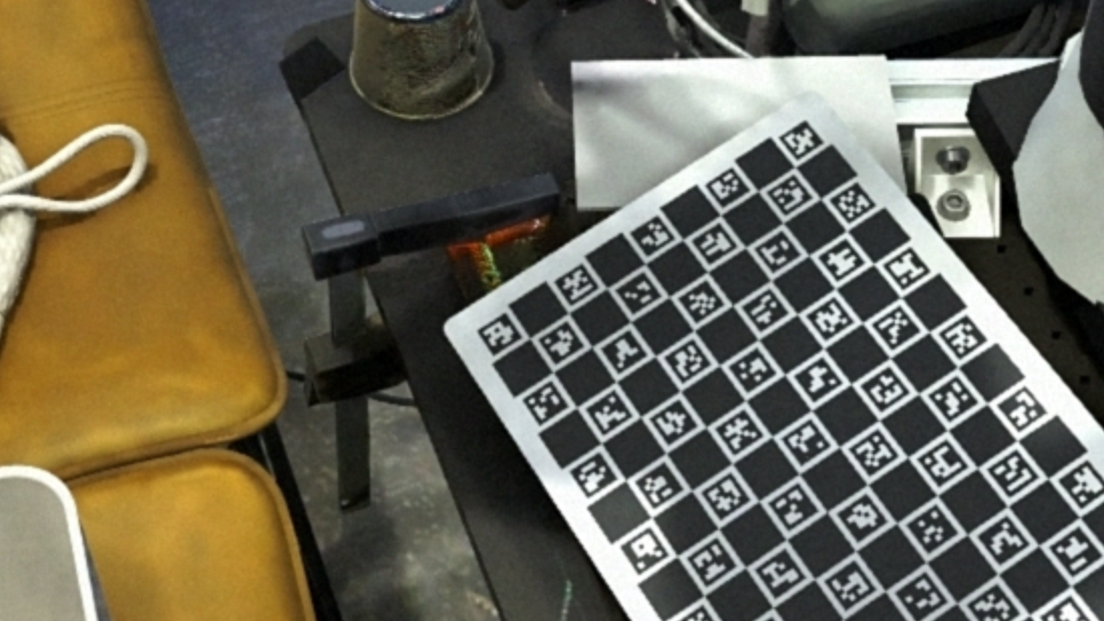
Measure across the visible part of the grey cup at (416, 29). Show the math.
True size: about 6.2 cm
Edges: (353, 29), (482, 29)
Size in pixels = 482 - 353 = 129 px
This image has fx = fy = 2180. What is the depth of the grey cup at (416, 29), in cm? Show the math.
Depth = focal length * true size / size in pixels = 2180 * 6.2 / 129 = 104.8 cm
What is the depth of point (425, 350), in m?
0.994
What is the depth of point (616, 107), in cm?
101.8
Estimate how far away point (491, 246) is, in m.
1.017
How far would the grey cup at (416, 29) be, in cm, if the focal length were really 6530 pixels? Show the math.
Depth = focal length * true size / size in pixels = 6530 * 6.2 / 129 = 313.8 cm
